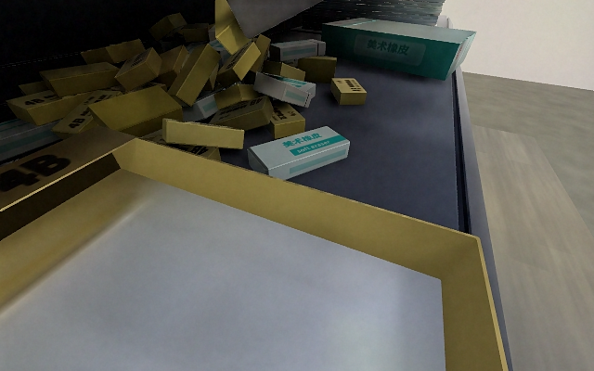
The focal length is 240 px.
The yellow eraser located at <231, 134> is at a depth of 12 cm.
In camera coordinates, point <327, 110> has a depth of 19 cm.
The white eraser located at <313, 50> is at a depth of 23 cm.
Comparing point <170, 277> with point <225, 68>, the nearer to the camera is point <170, 277>.
Along the camera's viewing axis, point <239, 61> is 18 cm out.
The distance separating the white eraser located at <313, 50> and the yellow eraser located at <231, 134> is roughly 15 cm.
Measured from the camera, point <442, 352> is 7 cm away.
